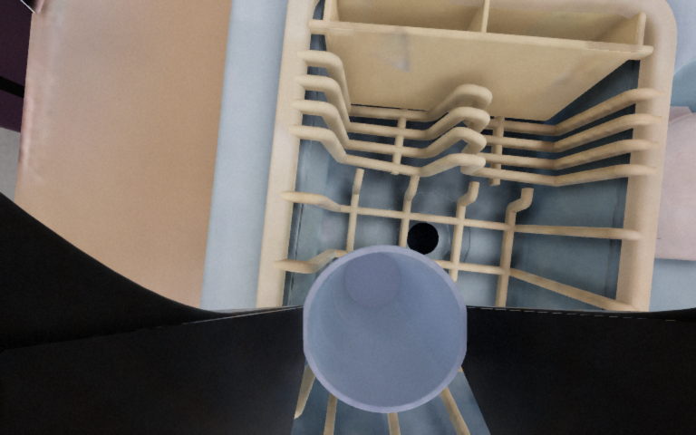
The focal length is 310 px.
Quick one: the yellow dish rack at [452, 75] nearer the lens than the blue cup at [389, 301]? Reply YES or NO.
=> YES.
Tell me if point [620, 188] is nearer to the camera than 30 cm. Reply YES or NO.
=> YES.
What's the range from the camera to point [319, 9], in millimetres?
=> Roughly 113 mm.
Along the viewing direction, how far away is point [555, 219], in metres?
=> Roughly 0.145 m.
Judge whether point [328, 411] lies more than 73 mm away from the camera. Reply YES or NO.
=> YES.
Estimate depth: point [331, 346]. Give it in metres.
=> Roughly 0.105 m.
